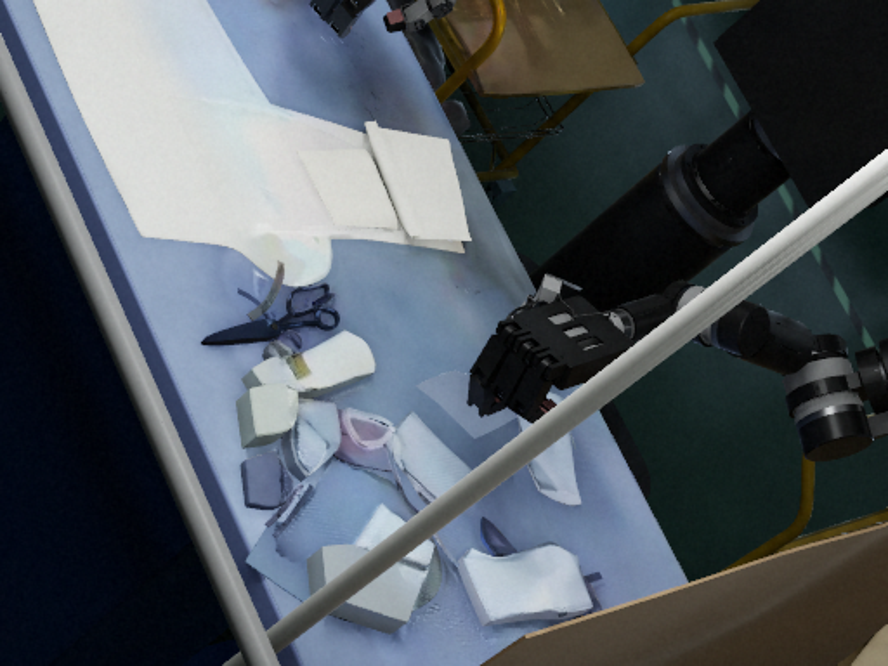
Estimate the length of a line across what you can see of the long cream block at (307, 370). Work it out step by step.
Physical span: about 6.0 cm
Edge pixels: (301, 352), (317, 396)
Span in the image = sqrt((317 - 301)^2 + (396 - 352)^2) = 47 px
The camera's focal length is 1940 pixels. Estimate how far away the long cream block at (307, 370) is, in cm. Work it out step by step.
Depth = focal length * physical span / span in the image = 1940 * 6.0 / 47 = 247.7 cm
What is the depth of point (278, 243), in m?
2.566
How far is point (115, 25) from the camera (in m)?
2.596
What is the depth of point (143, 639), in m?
2.748
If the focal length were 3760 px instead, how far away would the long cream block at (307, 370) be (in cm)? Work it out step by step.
Depth = focal length * physical span / span in the image = 3760 * 6.0 / 47 = 480.0 cm
